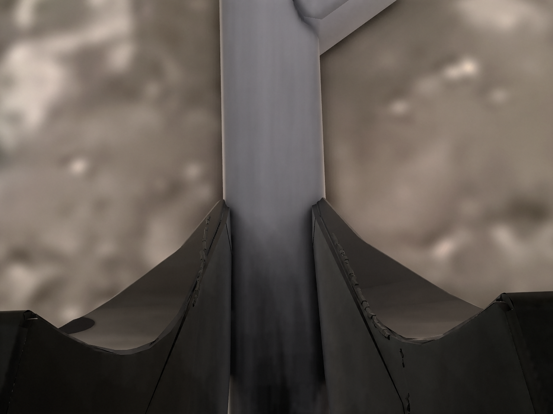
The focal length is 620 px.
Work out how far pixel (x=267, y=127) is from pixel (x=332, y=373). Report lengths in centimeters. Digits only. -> 5.4
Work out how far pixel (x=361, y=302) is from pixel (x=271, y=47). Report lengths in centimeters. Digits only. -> 7.5
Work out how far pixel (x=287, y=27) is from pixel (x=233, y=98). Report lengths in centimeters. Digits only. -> 2.0
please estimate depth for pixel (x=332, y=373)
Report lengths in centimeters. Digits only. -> 11.7
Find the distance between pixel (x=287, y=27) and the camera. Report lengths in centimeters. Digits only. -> 14.0
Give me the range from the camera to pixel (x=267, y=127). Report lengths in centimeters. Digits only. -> 13.6
